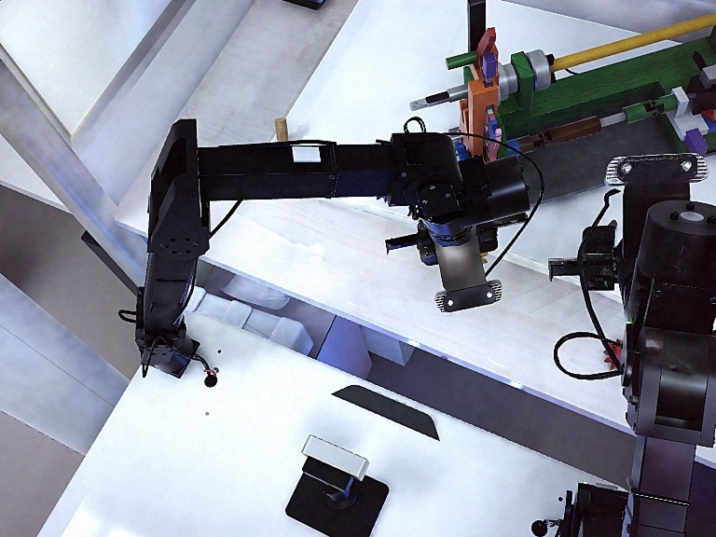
[INFO] the spot at pixel <211, 121> distance from viewpoint: 1.287 m
[INFO] which farther the spot at pixel <459, 183> or the brown cylindrical shaft at <576, 127>: the brown cylindrical shaft at <576, 127>
[INFO] the red lever at <490, 34> distance from lens: 0.806 m
[INFO] proximity winner the spot at pixel <446, 321> vs the spot at pixel <390, 240>: the spot at pixel <390, 240>
[INFO] distance from camera to the spot at pixel <658, 9>: 1.140 m
